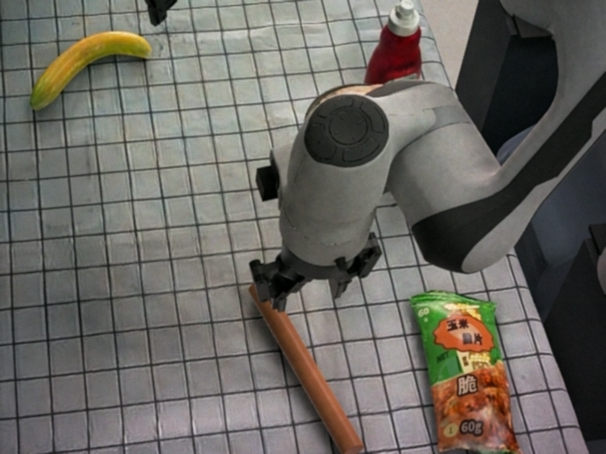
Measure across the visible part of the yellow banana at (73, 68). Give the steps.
True size ~ 16.3 cm
Opposite edges: (34, 87), (140, 36)
Size in the image = sqrt((140 - 34)**2 + (87 - 36)**2) = 118 px
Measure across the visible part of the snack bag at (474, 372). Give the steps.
True size ~ 9.1 cm
Opposite edges: (429, 380), (504, 367)
Size in the image = sqrt((504 - 429)**2 + (380 - 367)**2) = 76 px
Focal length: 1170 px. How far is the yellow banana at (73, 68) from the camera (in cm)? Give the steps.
Distance = focal length * true size / size in the image = 1170 * 16.3 / 118 = 161.6 cm
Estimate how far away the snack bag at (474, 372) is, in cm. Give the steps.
Distance = focal length * true size / size in the image = 1170 * 9.1 / 76 = 140.1 cm
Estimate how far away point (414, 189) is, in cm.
101.4
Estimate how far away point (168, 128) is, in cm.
155.2
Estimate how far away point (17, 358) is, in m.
1.343
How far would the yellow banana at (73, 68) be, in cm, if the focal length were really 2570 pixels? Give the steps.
Distance = focal length * true size / size in the image = 2570 * 16.3 / 118 = 355.0 cm
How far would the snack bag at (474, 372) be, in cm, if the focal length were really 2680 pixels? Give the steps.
Distance = focal length * true size / size in the image = 2680 * 9.1 / 76 = 320.9 cm
